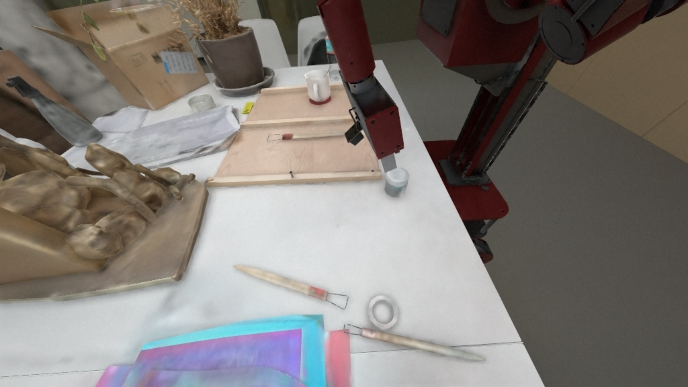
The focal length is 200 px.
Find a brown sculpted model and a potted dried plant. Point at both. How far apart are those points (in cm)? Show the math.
Brown sculpted model: pixel (64, 244), depth ≈ 32.0 cm
Potted dried plant: pixel (230, 68), depth ≈ 77.9 cm
Gap across the image ≈ 57.0 cm
Depth gap = 77.9 - 32.0 = 45.9 cm
Distance = √(gap across the image² + depth gap²) = √(57.0² + 45.9²) = 73.2 cm
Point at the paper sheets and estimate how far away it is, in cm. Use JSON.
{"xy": [145, 148], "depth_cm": 61.5}
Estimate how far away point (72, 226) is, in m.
0.334
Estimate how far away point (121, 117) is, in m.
0.787
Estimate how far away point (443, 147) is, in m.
1.121
